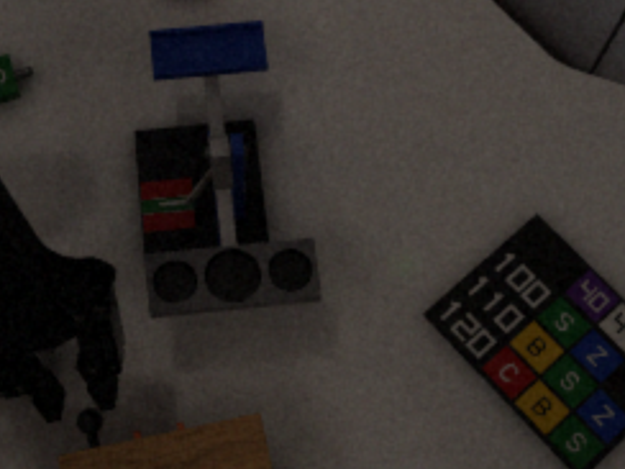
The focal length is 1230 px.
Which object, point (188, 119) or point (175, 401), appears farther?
point (188, 119)

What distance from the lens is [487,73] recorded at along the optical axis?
742 millimetres

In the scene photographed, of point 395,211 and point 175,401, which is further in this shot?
point 395,211

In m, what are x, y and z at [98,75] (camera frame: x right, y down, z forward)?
(-0.127, -0.095, 0.728)

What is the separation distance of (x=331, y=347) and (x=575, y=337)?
0.438ft

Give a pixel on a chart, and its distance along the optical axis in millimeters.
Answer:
[564, 324], 687 millimeters

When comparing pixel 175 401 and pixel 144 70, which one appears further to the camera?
pixel 144 70

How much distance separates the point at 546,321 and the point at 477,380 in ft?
0.167

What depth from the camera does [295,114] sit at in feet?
2.383

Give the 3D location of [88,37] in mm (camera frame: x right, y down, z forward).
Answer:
(-135, -119, 736)

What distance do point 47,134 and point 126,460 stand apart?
0.221 m

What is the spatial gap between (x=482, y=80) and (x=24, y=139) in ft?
0.898

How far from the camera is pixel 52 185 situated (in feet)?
2.304

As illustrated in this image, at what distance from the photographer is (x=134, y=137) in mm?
715

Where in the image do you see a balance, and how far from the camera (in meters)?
[195, 234], 0.688 meters

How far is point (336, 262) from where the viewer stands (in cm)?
69.6

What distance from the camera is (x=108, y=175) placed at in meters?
0.706

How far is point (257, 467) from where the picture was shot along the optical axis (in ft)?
1.915

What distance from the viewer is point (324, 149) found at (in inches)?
28.32
